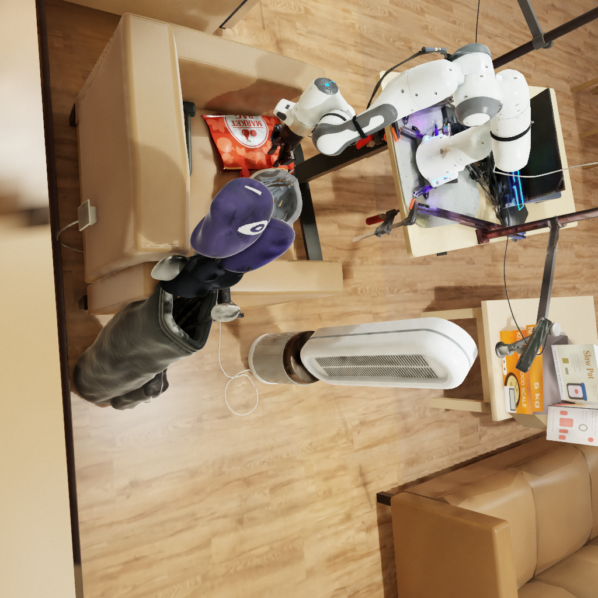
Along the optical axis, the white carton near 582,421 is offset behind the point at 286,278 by 0.82m.
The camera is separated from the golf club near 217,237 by 1.15m.
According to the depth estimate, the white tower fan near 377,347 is 1.73m from the camera.
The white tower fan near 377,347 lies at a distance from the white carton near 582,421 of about 1.34m.
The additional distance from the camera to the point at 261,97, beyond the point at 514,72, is 0.35m.
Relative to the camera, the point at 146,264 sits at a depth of 1.41m.
